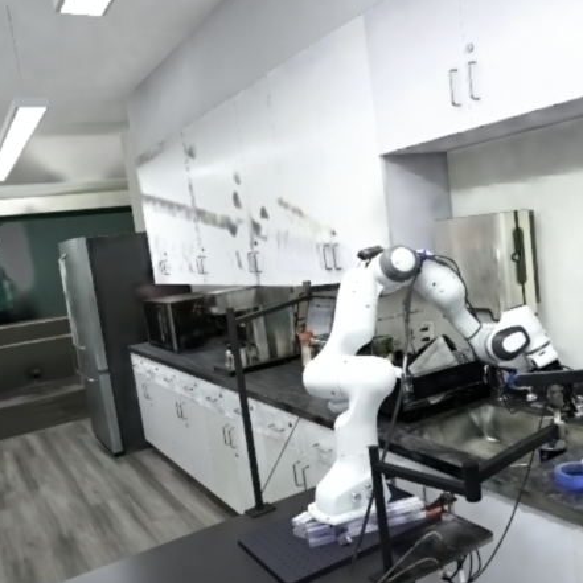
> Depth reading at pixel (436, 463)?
Roughly 1.8 m.
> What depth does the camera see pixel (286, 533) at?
I'd say 1.6 m.
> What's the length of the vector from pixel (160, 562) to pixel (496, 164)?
About 1.7 m, straight-line.
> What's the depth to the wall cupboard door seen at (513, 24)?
The camera is 1.7 m from the wall cupboard door seen at (513, 24).
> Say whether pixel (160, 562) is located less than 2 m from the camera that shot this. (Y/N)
Y
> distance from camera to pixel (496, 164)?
Depth: 2.2 m.
